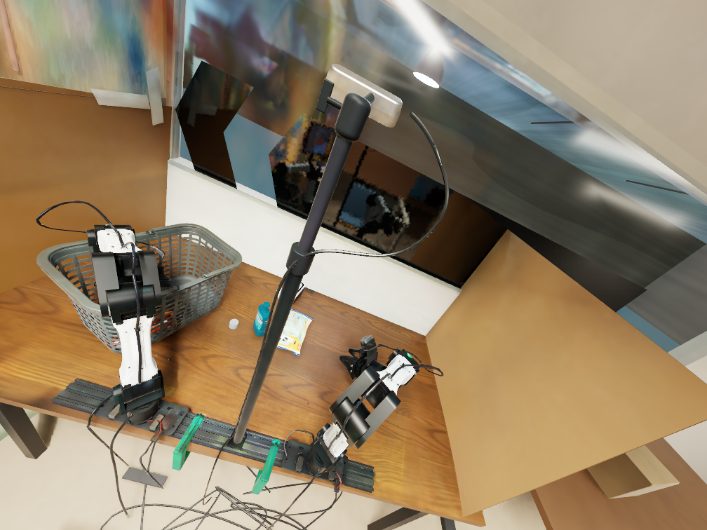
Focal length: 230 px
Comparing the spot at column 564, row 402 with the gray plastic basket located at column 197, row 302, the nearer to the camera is the spot at column 564, row 402.
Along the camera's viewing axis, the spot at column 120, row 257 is 48 centimetres out.
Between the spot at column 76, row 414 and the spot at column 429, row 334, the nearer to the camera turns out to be the spot at column 76, row 414.
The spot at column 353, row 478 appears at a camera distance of 72 centimetres.
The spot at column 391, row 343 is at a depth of 127 centimetres.
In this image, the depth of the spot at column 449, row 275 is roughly 127 centimetres.
